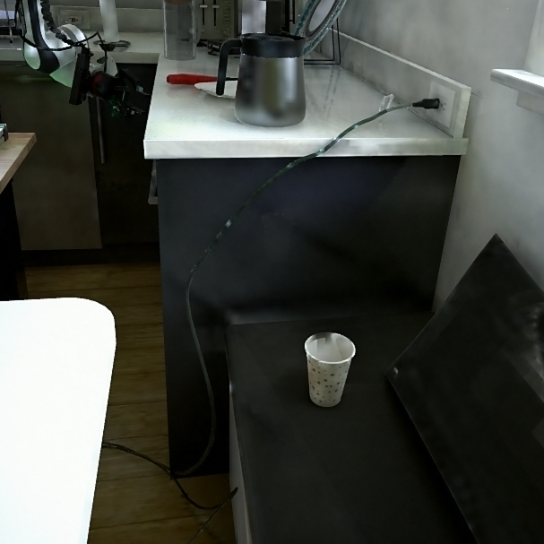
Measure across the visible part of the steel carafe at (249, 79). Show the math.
Actual size ~ 18.2 cm
Opposite edges: (216, 79), (304, 80)
Size in pixels = sqrt((304 - 216)**2 + (80 - 79)**2) = 88 px
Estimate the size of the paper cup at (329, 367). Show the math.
Actual size ~ 13.3 cm
Opposite edges: (329, 332), (329, 406)
Size in pixels = 406 - 332 = 74 px
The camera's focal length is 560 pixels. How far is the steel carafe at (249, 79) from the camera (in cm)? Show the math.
Depth = focal length * actual size / size in pixels = 560 * 18.2 / 88 = 115.8 cm
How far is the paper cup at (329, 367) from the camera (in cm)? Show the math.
Depth = focal length * actual size / size in pixels = 560 * 13.3 / 74 = 100.6 cm
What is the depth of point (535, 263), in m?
0.960
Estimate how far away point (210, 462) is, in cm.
144.3
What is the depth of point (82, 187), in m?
2.207
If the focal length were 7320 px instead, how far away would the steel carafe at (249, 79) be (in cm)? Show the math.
Depth = focal length * actual size / size in pixels = 7320 * 18.2 / 88 = 1513.9 cm
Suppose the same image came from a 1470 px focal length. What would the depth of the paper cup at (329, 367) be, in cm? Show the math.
Depth = focal length * actual size / size in pixels = 1470 * 13.3 / 74 = 264.2 cm
